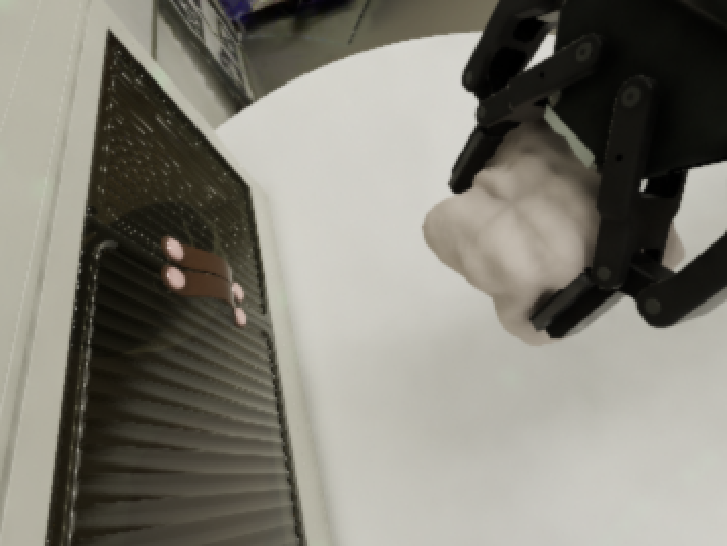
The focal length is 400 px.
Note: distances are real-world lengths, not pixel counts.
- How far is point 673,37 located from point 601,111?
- about 2.7 cm
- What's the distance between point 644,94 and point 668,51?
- about 1.4 cm
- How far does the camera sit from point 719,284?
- about 9.4 cm
